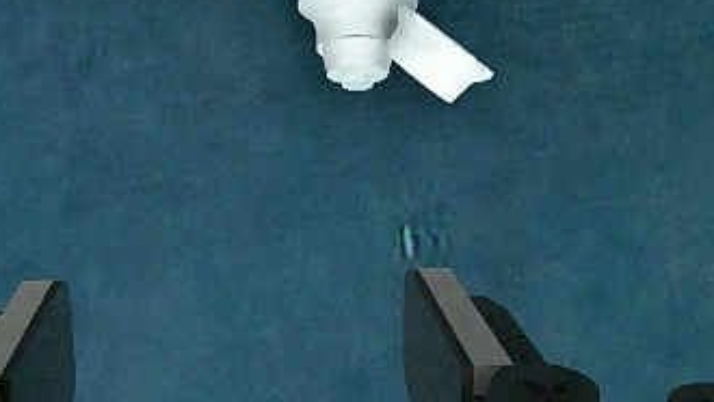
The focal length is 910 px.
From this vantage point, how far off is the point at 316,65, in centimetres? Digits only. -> 29.7
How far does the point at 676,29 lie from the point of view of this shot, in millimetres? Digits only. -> 309
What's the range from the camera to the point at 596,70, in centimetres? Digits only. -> 30.5
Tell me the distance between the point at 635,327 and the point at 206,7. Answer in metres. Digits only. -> 0.169
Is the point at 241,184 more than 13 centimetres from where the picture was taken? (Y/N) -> Y
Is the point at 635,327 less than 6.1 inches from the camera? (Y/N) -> N
